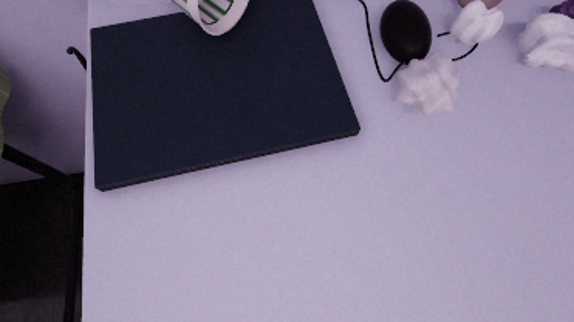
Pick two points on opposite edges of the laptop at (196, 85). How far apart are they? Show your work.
True span ≈ 30.4 cm
Endpoints: (92, 109), (333, 56)
Span in the image = sqrt((333 - 92)^2 + (109 - 56)^2) = 247 px
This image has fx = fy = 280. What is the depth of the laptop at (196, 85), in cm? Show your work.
Distance = focal length * true span / span in the image = 280 * 30.4 / 247 = 34.5 cm
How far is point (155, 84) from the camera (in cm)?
35.0
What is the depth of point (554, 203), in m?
0.32
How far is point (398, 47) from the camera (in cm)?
36.3
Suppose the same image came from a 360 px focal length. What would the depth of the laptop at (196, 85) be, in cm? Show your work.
Distance = focal length * true span / span in the image = 360 * 30.4 / 247 = 44.3 cm
